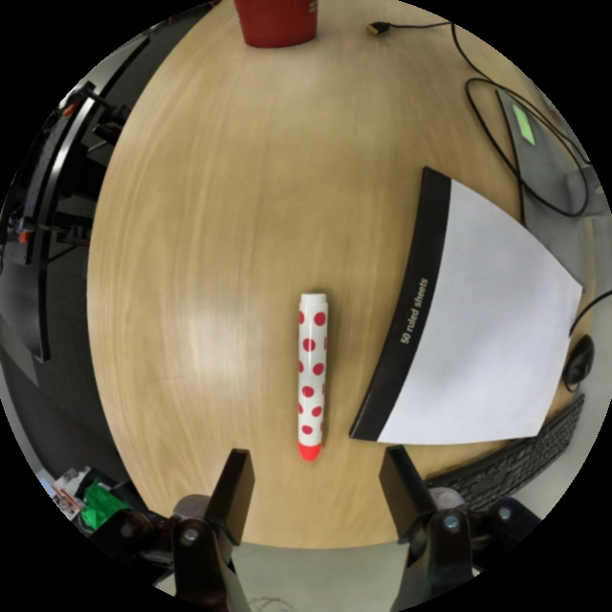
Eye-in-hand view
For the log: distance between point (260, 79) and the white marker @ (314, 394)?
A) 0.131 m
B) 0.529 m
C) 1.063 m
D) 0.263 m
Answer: D) 0.263 m
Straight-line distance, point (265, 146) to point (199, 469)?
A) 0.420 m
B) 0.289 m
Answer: B) 0.289 m
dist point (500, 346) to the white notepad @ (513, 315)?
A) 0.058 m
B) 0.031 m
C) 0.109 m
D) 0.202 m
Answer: B) 0.031 m
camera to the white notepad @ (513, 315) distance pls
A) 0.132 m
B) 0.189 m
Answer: A) 0.132 m
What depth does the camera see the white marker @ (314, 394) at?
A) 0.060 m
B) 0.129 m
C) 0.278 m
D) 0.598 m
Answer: B) 0.129 m
